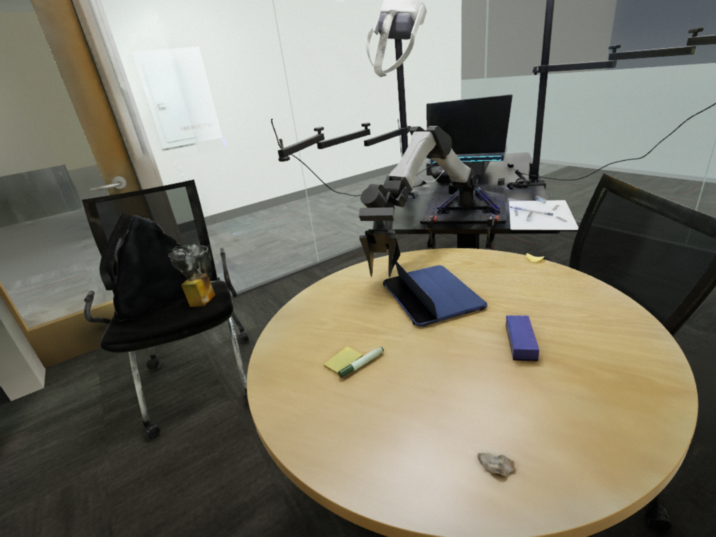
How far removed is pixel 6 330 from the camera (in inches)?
73.80

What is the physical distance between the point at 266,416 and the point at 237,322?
1.477m

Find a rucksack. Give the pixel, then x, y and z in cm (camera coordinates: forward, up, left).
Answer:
(138, 251), at (161.6, 7.1, 90.6)

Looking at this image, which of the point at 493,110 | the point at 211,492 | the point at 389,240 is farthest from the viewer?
the point at 493,110

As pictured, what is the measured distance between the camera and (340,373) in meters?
0.817

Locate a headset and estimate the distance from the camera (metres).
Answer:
(392,15), 1.448 metres

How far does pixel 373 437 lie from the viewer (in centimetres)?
68.5

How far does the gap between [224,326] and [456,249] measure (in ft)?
5.300

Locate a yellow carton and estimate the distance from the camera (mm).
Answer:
(203,294), 1663 mm

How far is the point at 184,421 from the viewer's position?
1.723 m

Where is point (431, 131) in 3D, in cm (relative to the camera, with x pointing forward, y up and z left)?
(117.3, 41.2, -21.9)

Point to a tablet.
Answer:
(424, 308)

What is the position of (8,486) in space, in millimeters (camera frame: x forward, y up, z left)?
(1528, -851, 1368)

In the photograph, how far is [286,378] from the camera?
84.8 centimetres

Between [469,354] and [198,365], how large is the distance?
65.65 inches

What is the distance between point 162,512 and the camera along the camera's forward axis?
4.470 feet

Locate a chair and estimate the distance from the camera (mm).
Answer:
(144,331), 1548 mm

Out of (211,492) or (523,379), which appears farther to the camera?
(211,492)

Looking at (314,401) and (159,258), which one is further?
(159,258)

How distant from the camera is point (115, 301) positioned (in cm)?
157.2

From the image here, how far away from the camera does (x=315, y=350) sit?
0.921 metres

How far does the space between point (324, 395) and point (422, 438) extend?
0.217m
